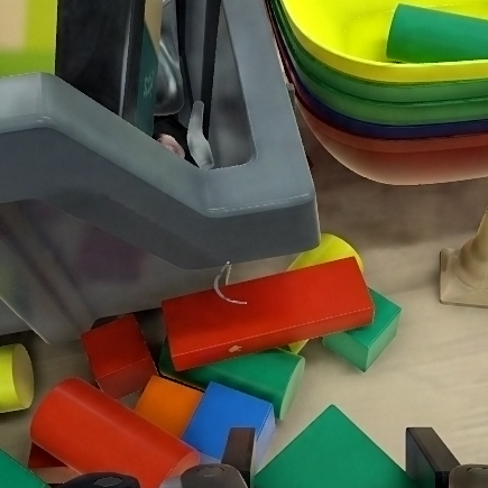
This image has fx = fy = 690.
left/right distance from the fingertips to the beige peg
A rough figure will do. Right: 0.08 metres
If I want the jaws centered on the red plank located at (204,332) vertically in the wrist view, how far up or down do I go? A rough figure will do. Up: 0.02 metres
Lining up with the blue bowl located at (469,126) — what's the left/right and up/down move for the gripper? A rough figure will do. Right: 0.07 metres / up: 0.11 metres
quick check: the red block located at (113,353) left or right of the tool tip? Left
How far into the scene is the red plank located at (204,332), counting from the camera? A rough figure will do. 0.29 metres
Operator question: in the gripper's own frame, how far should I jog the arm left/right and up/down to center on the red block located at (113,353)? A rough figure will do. Left: 0.09 metres / up: 0.01 metres
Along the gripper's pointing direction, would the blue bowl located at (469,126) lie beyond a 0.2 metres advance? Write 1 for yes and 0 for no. 0
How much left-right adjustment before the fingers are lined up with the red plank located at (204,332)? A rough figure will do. Left: 0.05 metres
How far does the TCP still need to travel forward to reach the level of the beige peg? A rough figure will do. 0.15 metres
